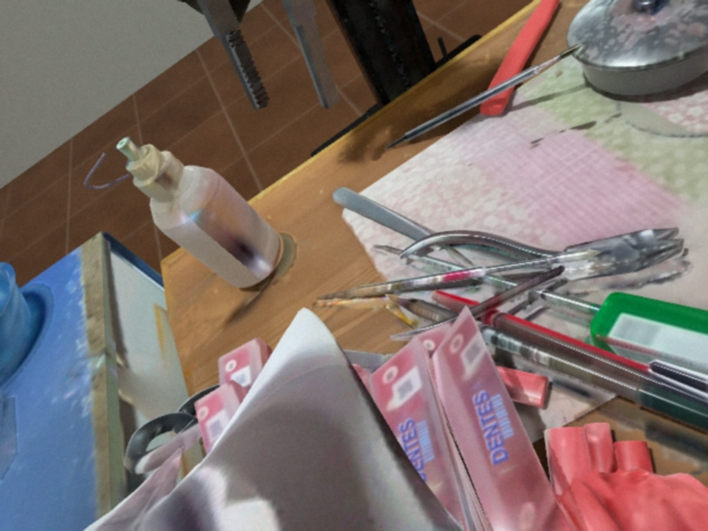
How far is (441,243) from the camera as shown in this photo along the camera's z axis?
12.02 inches

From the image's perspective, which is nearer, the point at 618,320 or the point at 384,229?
the point at 618,320

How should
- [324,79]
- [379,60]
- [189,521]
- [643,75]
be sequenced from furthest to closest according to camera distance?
[379,60] → [324,79] → [643,75] → [189,521]

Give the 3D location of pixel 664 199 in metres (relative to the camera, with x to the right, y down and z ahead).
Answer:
(0.158, -0.034, 0.263)

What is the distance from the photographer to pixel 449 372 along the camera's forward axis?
0.709 feet

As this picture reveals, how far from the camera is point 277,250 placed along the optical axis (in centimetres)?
36.0

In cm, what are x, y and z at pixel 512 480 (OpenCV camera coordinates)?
(5.6, 7.6, 18.2)

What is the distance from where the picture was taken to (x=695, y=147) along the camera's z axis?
10.73 inches

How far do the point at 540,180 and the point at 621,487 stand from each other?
17.5 cm

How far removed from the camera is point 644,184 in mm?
273

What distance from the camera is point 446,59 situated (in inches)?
41.89

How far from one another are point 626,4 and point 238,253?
27.8cm

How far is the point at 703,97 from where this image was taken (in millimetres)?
288

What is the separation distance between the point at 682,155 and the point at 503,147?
0.099m

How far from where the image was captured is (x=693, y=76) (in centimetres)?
29.3

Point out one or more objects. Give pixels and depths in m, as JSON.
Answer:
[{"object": "flat metal spatula", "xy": [412, 228], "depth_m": 0.325}, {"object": "pink tooth box", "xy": [485, 429], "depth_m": 0.196}, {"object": "plastic bottle", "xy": [196, 217], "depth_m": 0.306}, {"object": "red wax offcuts", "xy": [570, 443], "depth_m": 0.210}]

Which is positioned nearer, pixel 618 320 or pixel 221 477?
pixel 221 477

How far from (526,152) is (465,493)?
21.1 cm
